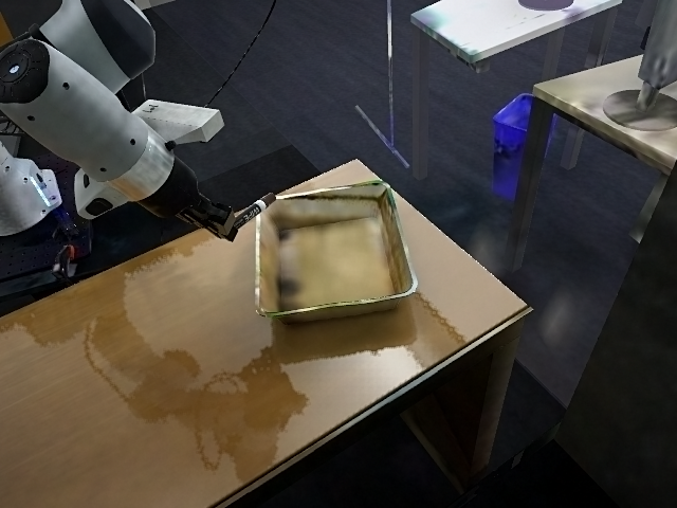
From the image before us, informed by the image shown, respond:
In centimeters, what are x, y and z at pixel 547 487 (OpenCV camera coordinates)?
(56.9, 63.5, 137.6)

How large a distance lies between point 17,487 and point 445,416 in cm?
85.8

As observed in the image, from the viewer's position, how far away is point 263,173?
2.53 metres

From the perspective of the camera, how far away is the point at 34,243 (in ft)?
3.78

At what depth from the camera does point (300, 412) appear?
739 mm

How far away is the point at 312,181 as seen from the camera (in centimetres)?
111.6

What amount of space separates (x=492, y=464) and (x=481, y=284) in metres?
0.81

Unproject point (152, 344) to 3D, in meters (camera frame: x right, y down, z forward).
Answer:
(-0.306, 0.149, 0.854)

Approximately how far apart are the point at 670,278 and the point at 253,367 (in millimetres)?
724

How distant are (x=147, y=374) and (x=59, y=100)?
46.9cm

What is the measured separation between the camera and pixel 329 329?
835mm

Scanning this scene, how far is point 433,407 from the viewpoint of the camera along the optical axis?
1.26 metres

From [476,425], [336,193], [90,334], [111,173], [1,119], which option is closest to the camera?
[111,173]

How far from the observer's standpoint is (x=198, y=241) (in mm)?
1019

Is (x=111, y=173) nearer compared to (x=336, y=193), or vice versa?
(x=111, y=173)

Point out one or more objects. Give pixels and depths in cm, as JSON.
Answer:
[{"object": "tray", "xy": [329, 247], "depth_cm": 96.7}, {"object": "marker", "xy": [260, 207], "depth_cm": 81.6}]

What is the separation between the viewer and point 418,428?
57.27 inches

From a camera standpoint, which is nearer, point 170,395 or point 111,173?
point 111,173
